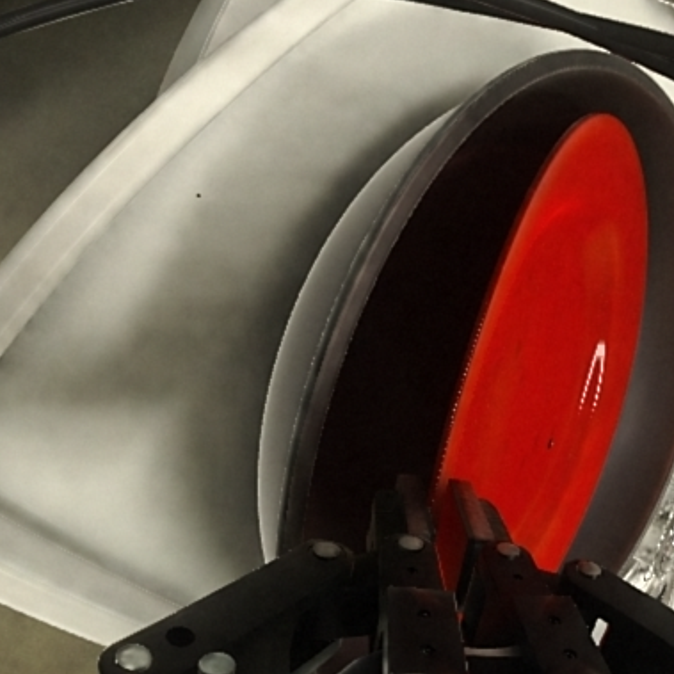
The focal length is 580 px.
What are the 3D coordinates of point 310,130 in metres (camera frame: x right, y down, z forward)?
(-0.008, -0.066, 0.180)

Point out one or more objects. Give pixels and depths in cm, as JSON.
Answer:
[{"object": "red plate", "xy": [550, 424], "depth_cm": 28.4}]

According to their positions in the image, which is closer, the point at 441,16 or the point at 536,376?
the point at 441,16

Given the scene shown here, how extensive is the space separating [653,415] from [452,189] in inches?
8.86

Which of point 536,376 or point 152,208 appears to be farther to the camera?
point 536,376

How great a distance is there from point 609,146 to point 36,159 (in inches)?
30.21

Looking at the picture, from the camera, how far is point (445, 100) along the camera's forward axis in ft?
0.698

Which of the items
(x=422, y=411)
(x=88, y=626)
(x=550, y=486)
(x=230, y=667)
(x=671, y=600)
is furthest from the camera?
(x=671, y=600)

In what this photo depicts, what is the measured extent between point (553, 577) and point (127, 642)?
93mm

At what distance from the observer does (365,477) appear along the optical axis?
22.4cm

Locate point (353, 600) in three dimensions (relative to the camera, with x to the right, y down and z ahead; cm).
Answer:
(0.3, 5.3, 11.0)

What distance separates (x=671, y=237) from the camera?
292mm

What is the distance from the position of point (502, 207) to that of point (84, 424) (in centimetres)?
18.4

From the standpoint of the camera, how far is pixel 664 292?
31.6 centimetres

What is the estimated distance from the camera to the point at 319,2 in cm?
14.2

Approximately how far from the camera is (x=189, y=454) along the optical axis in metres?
0.178

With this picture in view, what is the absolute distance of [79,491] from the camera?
0.156 meters

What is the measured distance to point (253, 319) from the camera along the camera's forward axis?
0.599 feet
